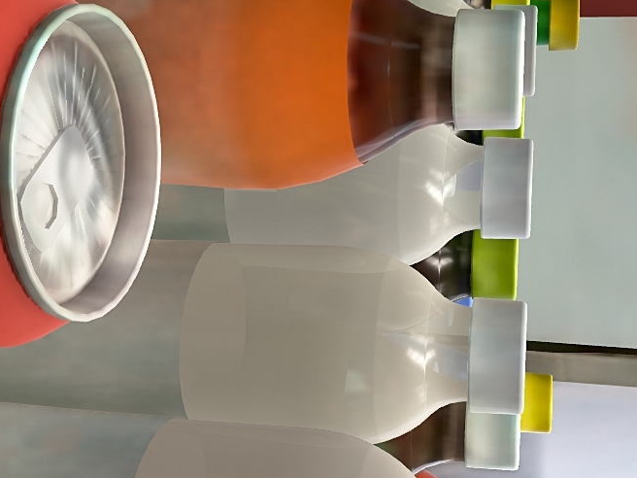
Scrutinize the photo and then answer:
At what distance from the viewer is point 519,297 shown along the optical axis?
105.5 cm

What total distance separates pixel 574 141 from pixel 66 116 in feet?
3.506

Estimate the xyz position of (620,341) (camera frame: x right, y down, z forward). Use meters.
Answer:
(0.339, 0.115, 1.007)

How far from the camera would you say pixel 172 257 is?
26.4 cm

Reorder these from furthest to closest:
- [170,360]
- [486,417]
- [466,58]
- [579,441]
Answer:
[579,441] > [486,417] > [170,360] > [466,58]

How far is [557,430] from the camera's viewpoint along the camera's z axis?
44.57 inches

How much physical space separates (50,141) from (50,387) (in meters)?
0.132

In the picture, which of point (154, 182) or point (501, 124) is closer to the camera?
point (154, 182)

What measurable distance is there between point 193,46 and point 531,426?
30.6cm

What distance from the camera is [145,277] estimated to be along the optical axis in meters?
0.259

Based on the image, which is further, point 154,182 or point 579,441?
point 579,441

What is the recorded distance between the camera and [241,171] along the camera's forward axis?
0.228 meters

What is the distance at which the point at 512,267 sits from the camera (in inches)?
13.20

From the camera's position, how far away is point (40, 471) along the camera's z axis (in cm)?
22.8

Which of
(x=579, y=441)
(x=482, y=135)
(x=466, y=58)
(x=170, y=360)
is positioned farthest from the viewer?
(x=579, y=441)

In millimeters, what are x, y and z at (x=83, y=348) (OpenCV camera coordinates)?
(-67, 31, 257)

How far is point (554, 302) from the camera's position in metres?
1.044

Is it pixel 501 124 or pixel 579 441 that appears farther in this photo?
pixel 579 441

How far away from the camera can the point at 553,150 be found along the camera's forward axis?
1149mm

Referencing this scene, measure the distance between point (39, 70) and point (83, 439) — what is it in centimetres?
12.0

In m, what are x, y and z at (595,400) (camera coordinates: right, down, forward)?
(0.318, 0.185, 1.029)

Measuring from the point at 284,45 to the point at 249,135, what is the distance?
2.4 cm

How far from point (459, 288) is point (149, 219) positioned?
0.617 ft
